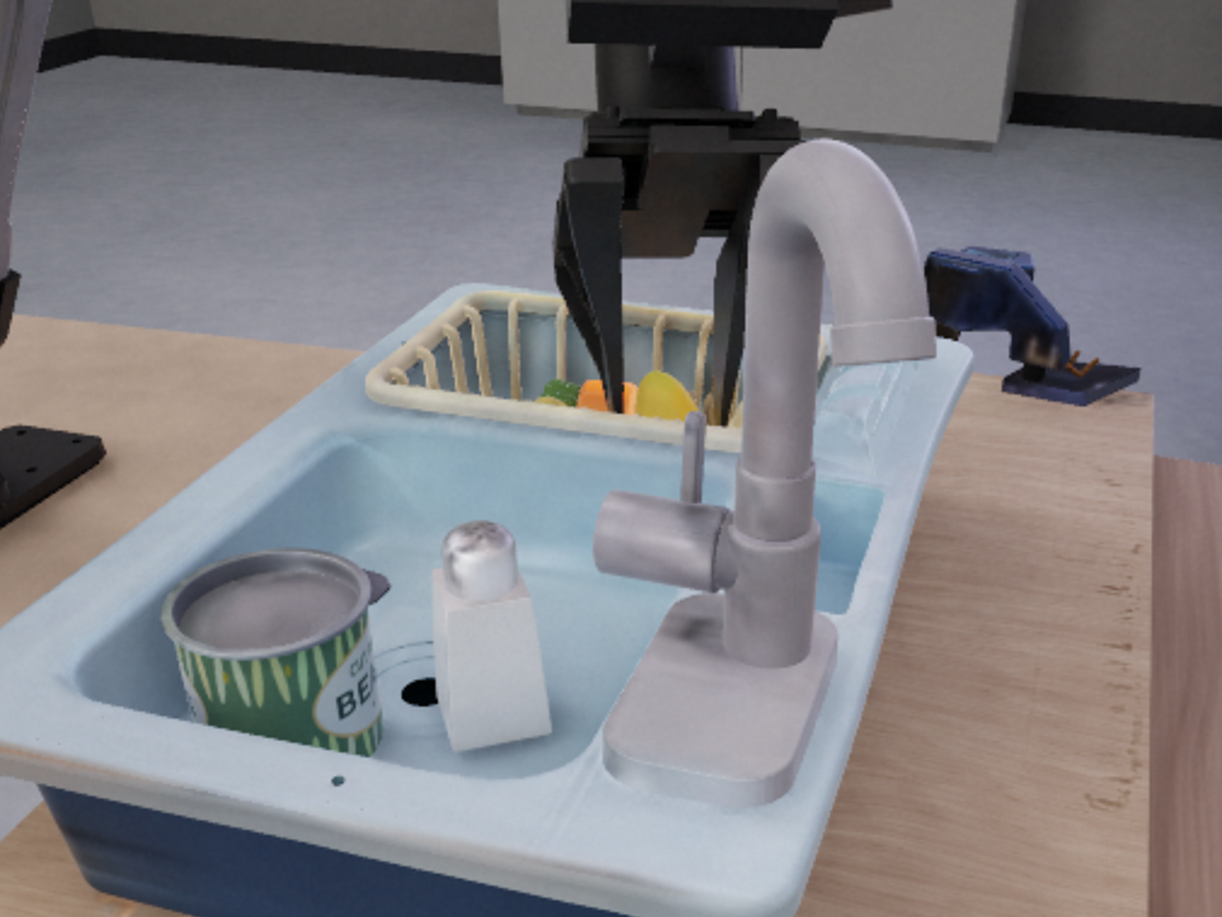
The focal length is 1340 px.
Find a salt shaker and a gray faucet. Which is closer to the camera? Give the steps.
Salt shaker: at (475, 659), depth: about 44.2 cm
Gray faucet: at (647, 538), depth: about 38.0 cm
Depths: 38.0 < 44.2
Closer to the camera: gray faucet
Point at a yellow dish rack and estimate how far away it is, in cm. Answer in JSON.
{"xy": [606, 427], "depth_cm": 54.1}
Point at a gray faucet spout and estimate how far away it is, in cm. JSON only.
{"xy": [799, 202], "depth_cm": 29.2}
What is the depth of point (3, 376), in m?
0.92
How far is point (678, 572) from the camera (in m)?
0.38
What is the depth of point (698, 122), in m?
0.49
